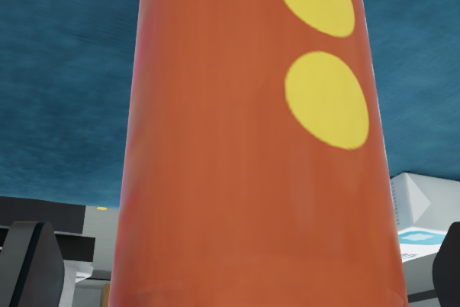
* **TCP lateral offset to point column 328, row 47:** right by 0.015 m
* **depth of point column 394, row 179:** 0.373 m
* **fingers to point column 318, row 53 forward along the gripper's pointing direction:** 0.010 m
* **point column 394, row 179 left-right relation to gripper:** right
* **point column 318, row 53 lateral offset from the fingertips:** right by 0.012 m
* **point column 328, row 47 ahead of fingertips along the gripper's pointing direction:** 0.013 m
